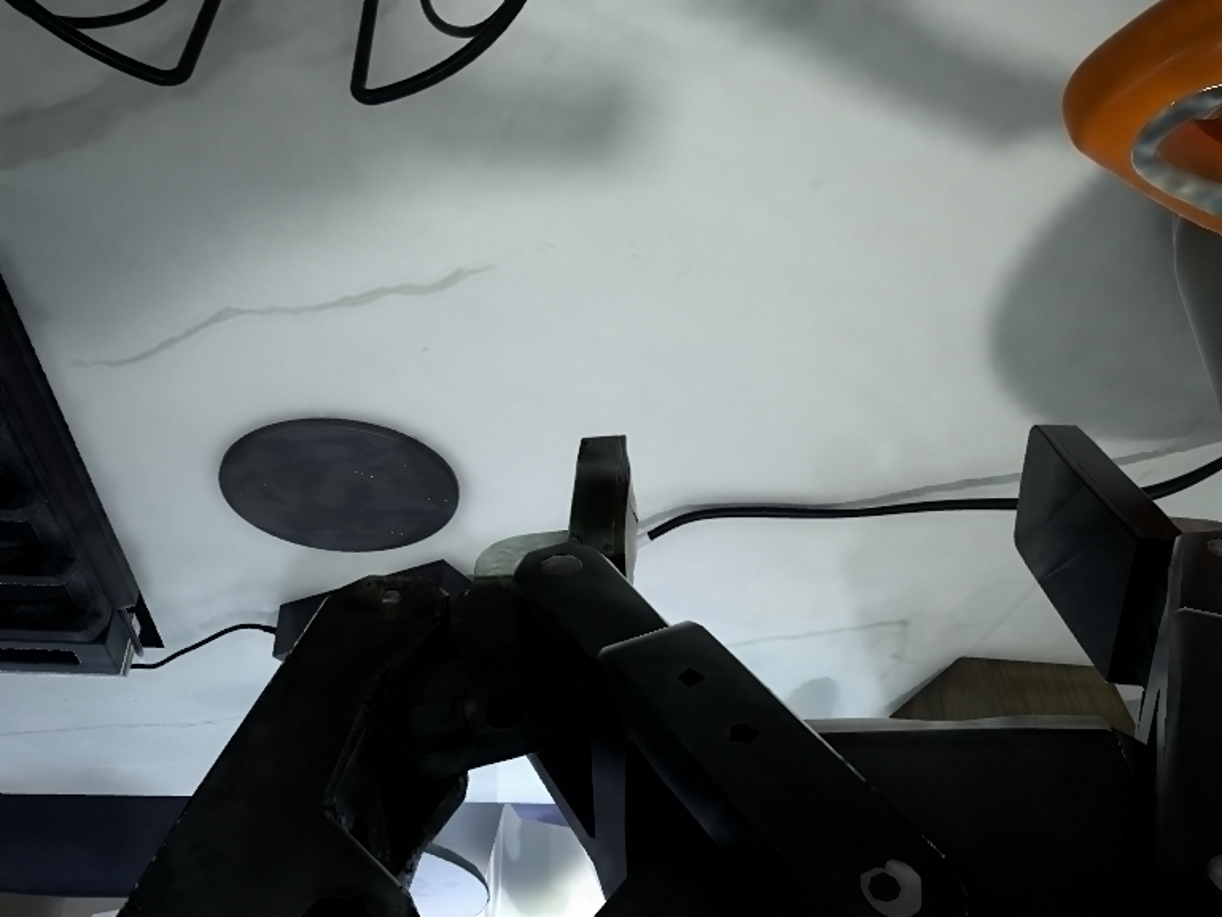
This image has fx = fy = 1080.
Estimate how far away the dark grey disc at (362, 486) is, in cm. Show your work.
Physical span ~ 11.2 cm
Endpoints: (218, 477), (459, 493)
Span in the image = sqrt((459 - 218)**2 + (493 - 477)**2) = 242 px
Distance from the camera = focal length * physical span / span in the image = 1080 * 11.2 / 242 = 50.0 cm
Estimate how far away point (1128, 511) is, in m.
0.14
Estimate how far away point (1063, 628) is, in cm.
68.2
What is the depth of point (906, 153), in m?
0.36
